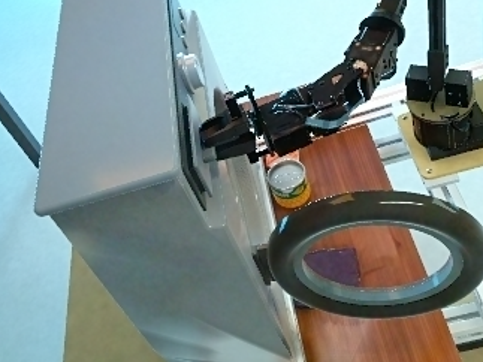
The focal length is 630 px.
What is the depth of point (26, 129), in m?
2.362
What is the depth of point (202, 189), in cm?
62.3
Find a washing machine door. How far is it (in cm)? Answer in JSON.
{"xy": [334, 241], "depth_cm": 71.3}
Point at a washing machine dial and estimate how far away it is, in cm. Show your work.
Location: (190, 68)
Edges: (185, 55), (196, 89)
Apparent size = √((196 − 185)² + (89 − 55)²) = 36 px
Real size ≈ 4.1 cm
Distance = focal length × real size ÷ apparent size = 630 × 4.1 ÷ 36 = 71.8 cm
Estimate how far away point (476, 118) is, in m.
0.956
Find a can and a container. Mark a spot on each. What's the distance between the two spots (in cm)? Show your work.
Can: pixel (302, 187), depth ≈ 105.8 cm
Container: pixel (287, 180), depth ≈ 106.9 cm
Offset across the image ≈ 2.6 cm
Depth offset = 106.9 − 105.8 = 1.1 cm
Total distance = √(offset across the image² + depth offset²) = √(2.6² + 1.1²) = 2.8 cm
